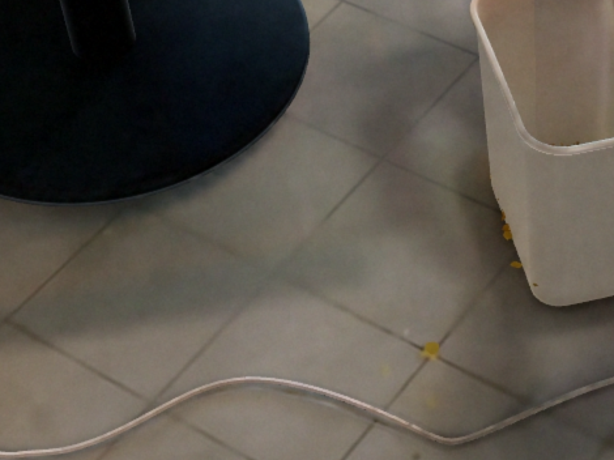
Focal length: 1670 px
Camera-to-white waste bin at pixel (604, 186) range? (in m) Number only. 1.54
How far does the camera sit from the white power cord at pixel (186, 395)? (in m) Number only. 1.65
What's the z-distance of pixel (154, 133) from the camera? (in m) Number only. 1.89
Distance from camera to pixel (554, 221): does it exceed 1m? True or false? True.
